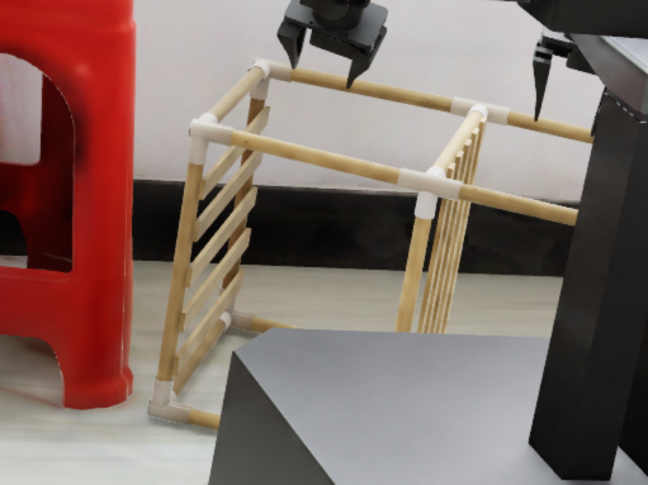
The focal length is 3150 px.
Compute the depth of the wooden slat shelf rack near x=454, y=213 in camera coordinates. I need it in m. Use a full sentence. The wooden slat shelf rack near x=454, y=213 is at a depth of 3.5 m.
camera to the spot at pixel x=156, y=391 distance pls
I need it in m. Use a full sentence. The scene depth at the spot at pixel x=156, y=391 is 3.5 m.
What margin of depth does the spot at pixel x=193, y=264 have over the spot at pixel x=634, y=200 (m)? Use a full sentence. The distance from the camera to the spot at pixel x=193, y=264 exceeds that to the spot at pixel x=634, y=200 by 0.7 m.
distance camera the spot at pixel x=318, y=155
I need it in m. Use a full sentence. The range from the camera to the spot at pixel x=318, y=155 is 3.4 m.
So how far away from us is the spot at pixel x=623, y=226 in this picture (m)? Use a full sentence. The distance from the camera to the spot at pixel x=623, y=226 is 2.8 m.
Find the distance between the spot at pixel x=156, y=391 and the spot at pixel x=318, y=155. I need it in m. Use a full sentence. Measured point to point, the spot at pixel x=156, y=391 and the spot at pixel x=318, y=155 are 0.3 m apart.
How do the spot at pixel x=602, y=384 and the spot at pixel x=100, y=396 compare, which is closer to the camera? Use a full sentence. In this photo, of the spot at pixel x=602, y=384 and the spot at pixel x=100, y=396, the one closer to the camera is the spot at pixel x=602, y=384.
